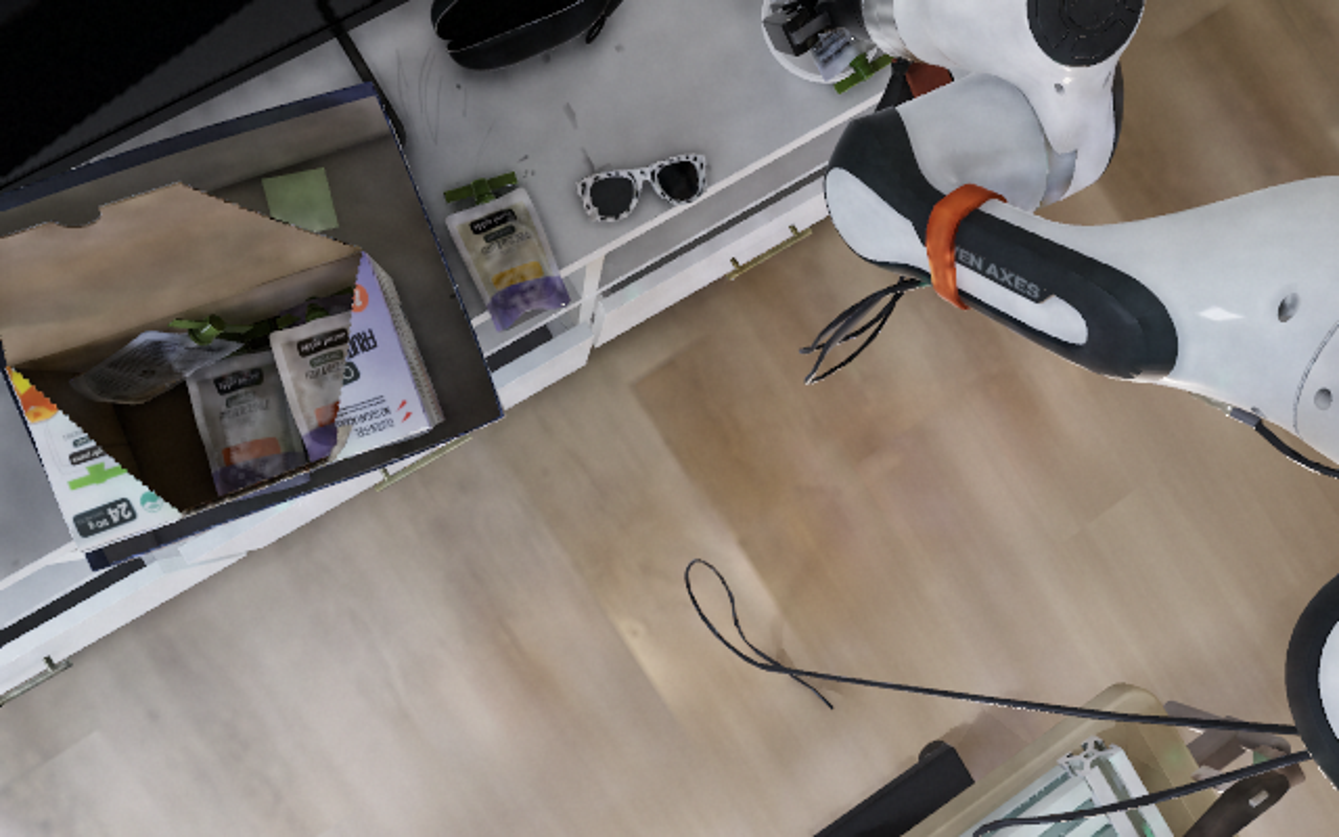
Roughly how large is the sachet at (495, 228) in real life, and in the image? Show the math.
Actual span ≈ 12.9 cm
Edge pixels: (475, 180), (533, 317)
Apparent span = √((533 − 475)² + (317 − 180)²) = 149 px
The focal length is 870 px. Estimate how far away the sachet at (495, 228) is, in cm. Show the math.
Depth = focal length × actual span ÷ apparent span = 870 × 12.9 ÷ 149 = 75.3 cm
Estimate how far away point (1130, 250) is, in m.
0.397
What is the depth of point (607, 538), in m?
1.357
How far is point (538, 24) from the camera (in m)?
0.742
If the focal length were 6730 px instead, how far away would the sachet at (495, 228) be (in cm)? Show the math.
Depth = focal length × actual span ÷ apparent span = 6730 × 12.9 ÷ 149 = 582.7 cm
